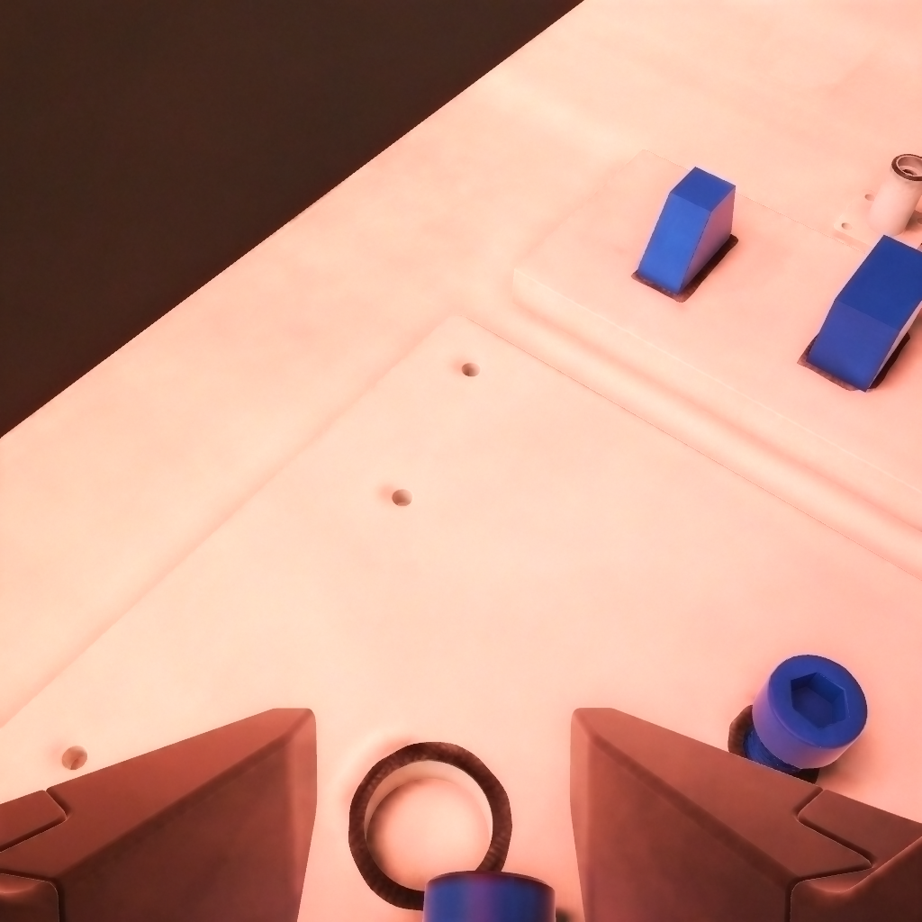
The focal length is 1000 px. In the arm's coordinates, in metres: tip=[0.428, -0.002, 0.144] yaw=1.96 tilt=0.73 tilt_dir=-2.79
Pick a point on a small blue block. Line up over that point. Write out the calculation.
Small blue block: at (682, 232)
Going straight down, the gripper lands at: (436, 879)
Error right in the image ~ 0.044 m
Error up in the image ~ 0.110 m
Image right, in the arm's axes = (cos(yaw), sin(yaw)) = (cos(1.96), sin(1.96)) = (-0.379, 0.925)
Image up, in the arm's axes = (-sin(yaw), cos(yaw)) = (-0.925, -0.379)
Move = error right * image right + error up * image up = 0.044 * (-0.379, 0.925) + 0.110 * (-0.925, -0.379) = (-0.118, -0.001) m
Goal = tip + move = (0.428, -0.002) + (-0.118, -0.001) = (0.310, -0.003) m
Distance to move = sqrt((-0.118)**2 + (-0.001)**2) = 0.118 m
Lined up before the move (within 0.02 m)? 0.118 >= 0.02, so no
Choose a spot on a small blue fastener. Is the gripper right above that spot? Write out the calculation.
Small blue fastener: at (809, 734)
Going straight down, the gripper lands at: (436, 879)
Error right in the image ~ 0.046 m
Error up in the image ~ 0.011 m
Image right, in the arm's axes = (cos(yaw), sin(yaw)) = (cos(1.96), sin(1.96)) = (-0.379, 0.925)
Image up, in the arm's axes = (-sin(yaw), cos(yaw)) = (-0.925, -0.379)
Move = error right * image right + error up * image up = 0.046 * (-0.379, 0.925) + 0.011 * (-0.925, -0.379) = (-0.028, 0.038) m
Goal = tip + move = (0.428, -0.002) + (-0.028, 0.038) = (0.400, 0.036) m
Distance to move = sqrt((-0.028)**2 + 0.038**2) = 0.047 m
Lined up (within 0.02 m)? 0.047 >= 0.02, so no
